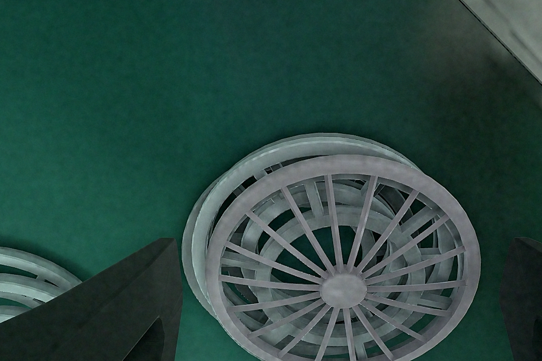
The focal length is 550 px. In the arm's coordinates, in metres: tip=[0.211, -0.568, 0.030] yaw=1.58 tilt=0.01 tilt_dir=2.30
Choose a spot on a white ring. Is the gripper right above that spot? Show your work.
White ring: pixel (31, 287)
Spot straight below the gripper: (335, 215)
Error right in the picture ≈ -0.066 m
Error up in the picture ≈ -0.015 m
Picture right, in the arm's axes = (cos(yaw), sin(yaw)) = (cos(1.58), sin(1.58)) = (-0.009, 1.000)
Picture up, in the arm's axes = (-sin(yaw), cos(yaw)) = (-1.000, -0.009)
Move = error right × picture right + error up × picture up = -0.066 × (-0.009, 1.000) + (-0.015) × (-1.000, -0.009) = (0.016, -0.066) m
Target = tip + move = (0.211, -0.568) + (0.016, -0.066) = (0.227, -0.634) m
Length of the move = √(0.016² + (-0.066)²) = 0.068 m
Lined up (within 0.02 m)? 0.068 ≥ 0.02, so no
